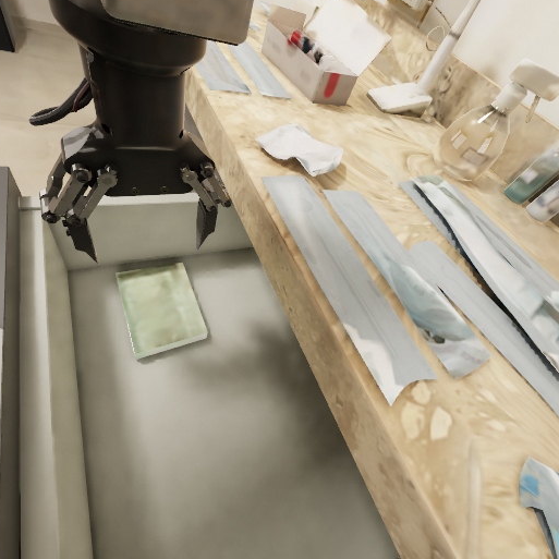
Is the crumpled white packet at (x=319, y=159) at less than 700 millimeters from the camera?
a: Yes
b: No

a: Yes

How far is the open carton at (x=354, y=40) from the spot at (x=476, y=104)?
a: 271 millimeters
b: 686 millimeters
c: 432 millimeters

a: 271 millimeters

Camera distance of the open carton at (x=354, y=40)?
a: 299 millimeters
b: 452 millimeters

b: 452 millimeters

